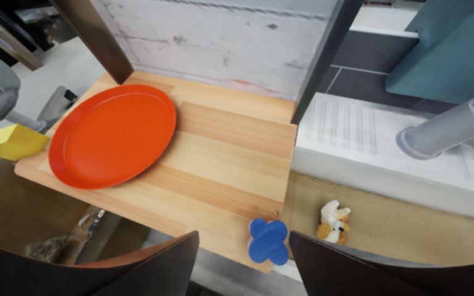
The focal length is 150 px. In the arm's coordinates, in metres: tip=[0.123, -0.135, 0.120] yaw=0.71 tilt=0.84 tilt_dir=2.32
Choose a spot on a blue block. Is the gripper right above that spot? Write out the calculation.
Blue block: at (272, 235)
Where the gripper would land: (244, 230)
Error right in the image: about 0.027 m
Error up in the image: about -0.002 m
Image right, in the arm's axes = (cos(yaw), sin(yaw)) = (cos(0.71), sin(0.71)) = (0.758, 0.652)
Image up, in the arm's axes = (-sin(yaw), cos(yaw)) = (-0.652, 0.758)
Move = error right * image right + error up * image up = 0.027 * (0.758, 0.652) + (-0.002) * (-0.652, 0.758) = (0.022, 0.016) m
Goal = tip + move = (0.123, -0.135) + (0.022, 0.016) = (0.145, -0.119) m
Distance to move = sqrt(0.022^2 + 0.016^2) = 0.027 m
Lined up (within 0.02 m)? 0.027 >= 0.02, so no
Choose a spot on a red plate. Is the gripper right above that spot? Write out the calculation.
Red plate: at (142, 116)
Where the gripper would land: (244, 230)
Error right in the image: about -0.167 m
Error up in the image: about 0.169 m
Image right, in the arm's axes = (cos(yaw), sin(yaw)) = (cos(0.71), sin(0.71)) = (0.758, 0.652)
Image up, in the arm's axes = (-sin(yaw), cos(yaw)) = (-0.652, 0.758)
Move = error right * image right + error up * image up = -0.167 * (0.758, 0.652) + 0.169 * (-0.652, 0.758) = (-0.237, 0.019) m
Goal = tip + move = (0.123, -0.135) + (-0.237, 0.019) = (-0.114, -0.116) m
Distance to move = sqrt((-0.237)^2 + 0.019^2) = 0.238 m
Lined up (within 0.02 m)? 0.238 >= 0.02, so no
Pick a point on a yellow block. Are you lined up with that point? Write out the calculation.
Yellow block: at (29, 139)
Where the gripper would land: (244, 230)
Error right in the image: about -0.316 m
Error up in the image: about 0.120 m
Image right, in the arm's axes = (cos(yaw), sin(yaw)) = (cos(0.71), sin(0.71)) = (0.758, 0.652)
Image up, in the arm's axes = (-sin(yaw), cos(yaw)) = (-0.652, 0.758)
Move = error right * image right + error up * image up = -0.316 * (0.758, 0.652) + 0.120 * (-0.652, 0.758) = (-0.318, -0.115) m
Goal = tip + move = (0.123, -0.135) + (-0.318, -0.115) = (-0.195, -0.250) m
Distance to move = sqrt((-0.318)^2 + (-0.115)^2) = 0.338 m
Lined up (within 0.02 m)? 0.338 >= 0.02, so no
